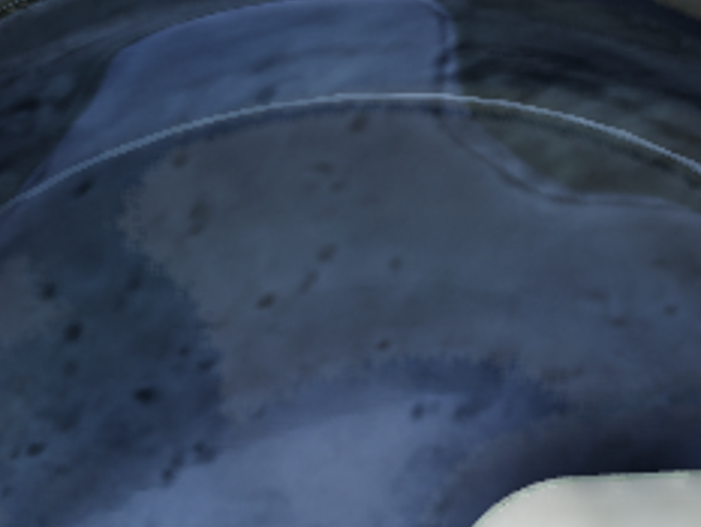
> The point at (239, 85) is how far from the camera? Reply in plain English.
About 151 millimetres from the camera.
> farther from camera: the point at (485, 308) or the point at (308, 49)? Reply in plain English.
Looks like the point at (485, 308).
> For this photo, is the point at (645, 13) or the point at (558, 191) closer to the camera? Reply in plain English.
The point at (645, 13) is in front.
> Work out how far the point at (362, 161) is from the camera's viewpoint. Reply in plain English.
Estimated at 162 millimetres.
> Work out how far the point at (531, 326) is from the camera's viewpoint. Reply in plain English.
I'd say 174 millimetres.
